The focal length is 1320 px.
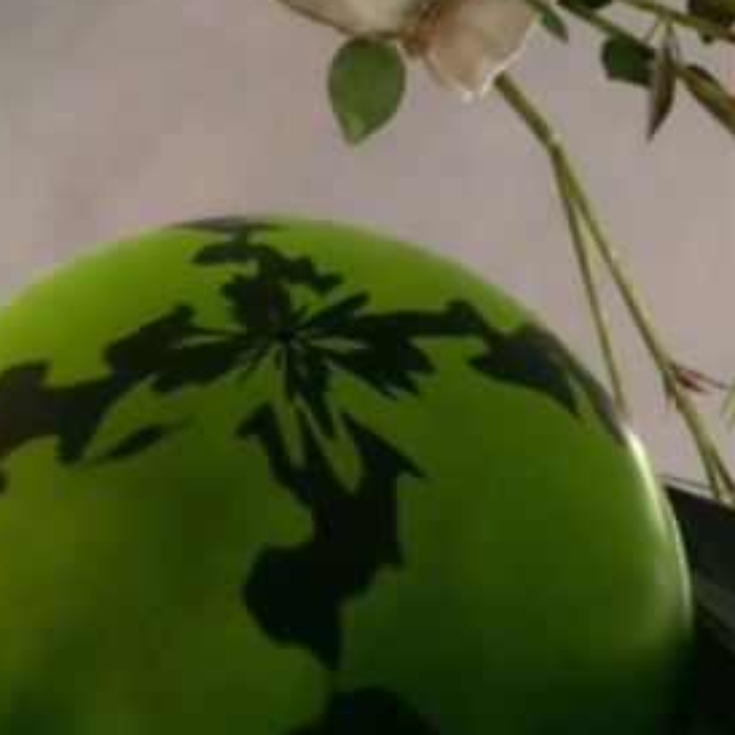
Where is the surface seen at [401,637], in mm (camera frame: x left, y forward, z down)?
(-3, 101, 20)

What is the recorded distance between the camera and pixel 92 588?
3.99 inches

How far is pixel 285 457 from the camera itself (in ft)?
0.34

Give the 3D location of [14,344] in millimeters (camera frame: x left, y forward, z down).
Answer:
(31, 117, -2)

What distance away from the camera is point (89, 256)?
12.8 centimetres

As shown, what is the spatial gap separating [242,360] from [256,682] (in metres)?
0.03

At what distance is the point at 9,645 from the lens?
0.10 metres

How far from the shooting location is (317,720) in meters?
0.10

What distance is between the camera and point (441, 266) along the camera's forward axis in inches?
5.04

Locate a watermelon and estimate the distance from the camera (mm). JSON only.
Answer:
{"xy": [468, 680], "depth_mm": 103}

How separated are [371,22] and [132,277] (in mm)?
286

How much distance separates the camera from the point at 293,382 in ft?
0.35

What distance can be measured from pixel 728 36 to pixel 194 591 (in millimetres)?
312

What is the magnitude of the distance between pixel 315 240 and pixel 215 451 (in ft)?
0.09

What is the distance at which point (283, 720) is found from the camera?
9.9 cm
